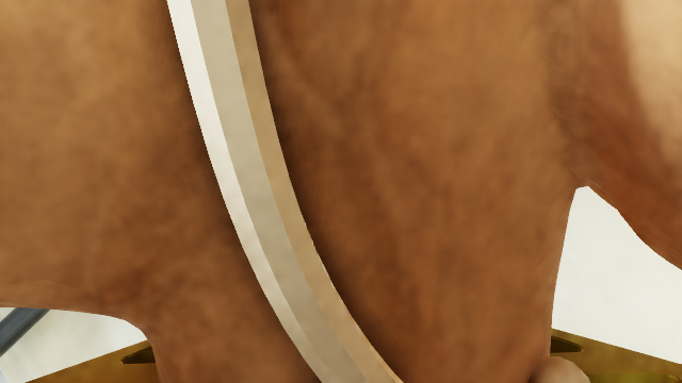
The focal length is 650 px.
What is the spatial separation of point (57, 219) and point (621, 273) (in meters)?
0.124

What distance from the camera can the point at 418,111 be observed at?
4.2cm

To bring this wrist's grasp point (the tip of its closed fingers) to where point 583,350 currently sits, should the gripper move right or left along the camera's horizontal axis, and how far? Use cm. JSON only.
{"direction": "right", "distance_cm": 2.8}

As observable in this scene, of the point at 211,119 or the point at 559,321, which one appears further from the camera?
the point at 559,321

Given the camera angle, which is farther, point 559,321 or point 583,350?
point 559,321

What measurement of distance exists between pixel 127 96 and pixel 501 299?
0.035 meters

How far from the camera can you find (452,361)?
0.177ft

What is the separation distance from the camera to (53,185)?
0.130 ft

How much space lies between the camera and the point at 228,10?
31mm

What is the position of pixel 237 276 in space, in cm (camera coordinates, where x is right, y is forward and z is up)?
(-0.8, 4.8, -0.6)

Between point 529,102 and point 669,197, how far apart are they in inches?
0.49

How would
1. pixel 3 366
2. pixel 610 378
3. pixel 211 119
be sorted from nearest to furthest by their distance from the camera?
pixel 211 119
pixel 610 378
pixel 3 366

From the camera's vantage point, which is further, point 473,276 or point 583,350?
point 583,350

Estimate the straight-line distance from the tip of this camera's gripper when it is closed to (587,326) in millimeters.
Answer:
67

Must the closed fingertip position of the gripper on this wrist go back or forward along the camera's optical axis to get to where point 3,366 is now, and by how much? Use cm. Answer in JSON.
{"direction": "forward", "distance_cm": 3.8}

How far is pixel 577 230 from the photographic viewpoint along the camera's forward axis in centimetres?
13.4

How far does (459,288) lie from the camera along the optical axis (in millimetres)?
51

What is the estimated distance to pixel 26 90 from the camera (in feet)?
0.118

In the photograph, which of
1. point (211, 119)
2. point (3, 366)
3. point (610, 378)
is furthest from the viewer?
point (3, 366)

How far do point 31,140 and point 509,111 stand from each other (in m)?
0.031

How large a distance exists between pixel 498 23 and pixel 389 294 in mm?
21

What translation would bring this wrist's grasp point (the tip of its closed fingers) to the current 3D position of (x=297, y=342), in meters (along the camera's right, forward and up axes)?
(-0.004, -0.054, 0.018)

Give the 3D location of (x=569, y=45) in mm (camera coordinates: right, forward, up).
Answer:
(15, 43, 10)

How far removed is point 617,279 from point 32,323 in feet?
0.390

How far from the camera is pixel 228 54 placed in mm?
32

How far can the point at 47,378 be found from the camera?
75 mm

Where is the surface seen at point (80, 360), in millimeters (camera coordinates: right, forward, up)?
(-53, 133, -35)
